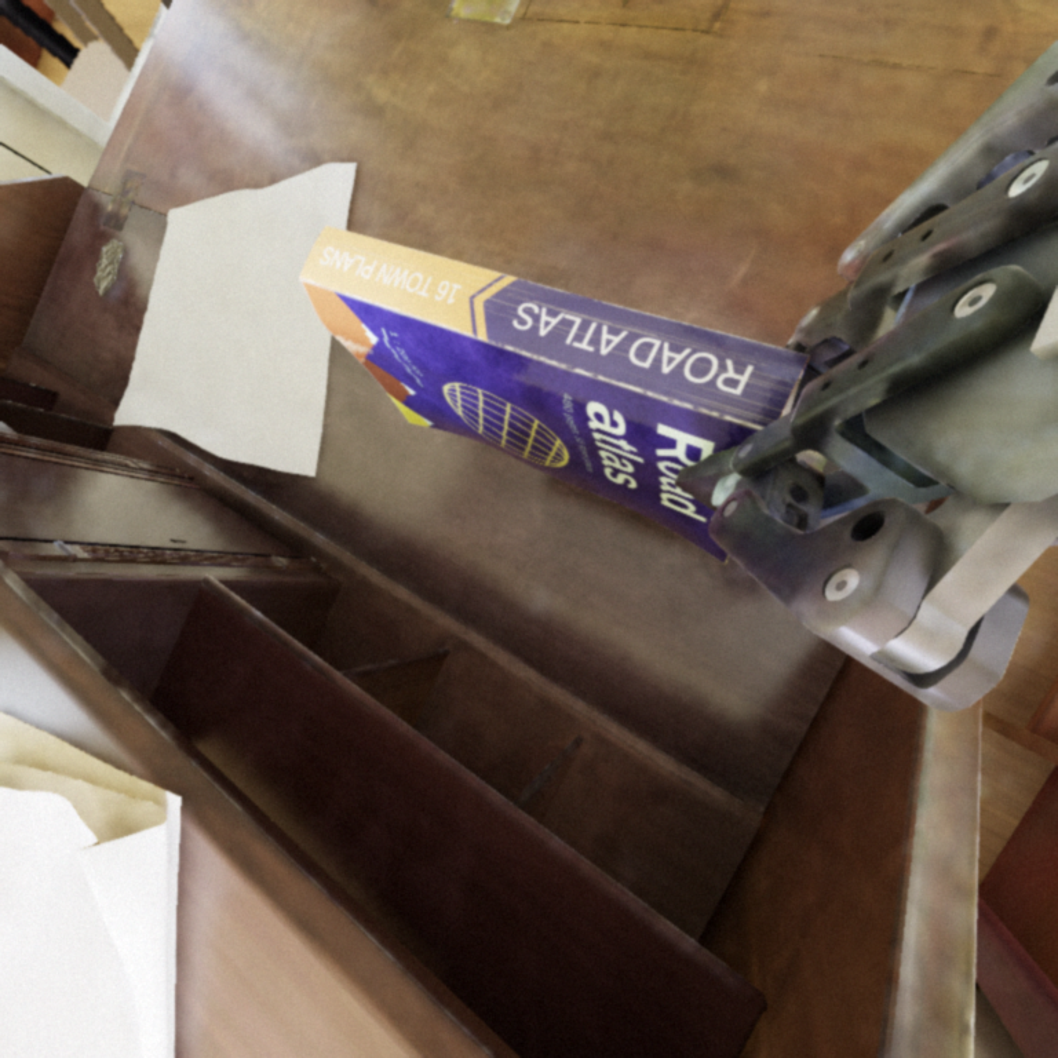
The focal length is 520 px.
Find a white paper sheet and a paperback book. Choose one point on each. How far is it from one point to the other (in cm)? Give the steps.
White paper sheet: pixel (248, 380), depth ≈ 51.9 cm
Paperback book: pixel (475, 375), depth ≈ 19.4 cm
Difference in the image plane ≈ 27.5 cm
Depth difference = 51.9 − 19.4 = 32.5 cm
Total distance = √(difference in the image plane² + depth difference²) = √(27.5² + 32.5²) = 42.6 cm
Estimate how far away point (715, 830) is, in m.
0.329
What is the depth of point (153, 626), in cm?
31.2
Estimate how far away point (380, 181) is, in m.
0.492
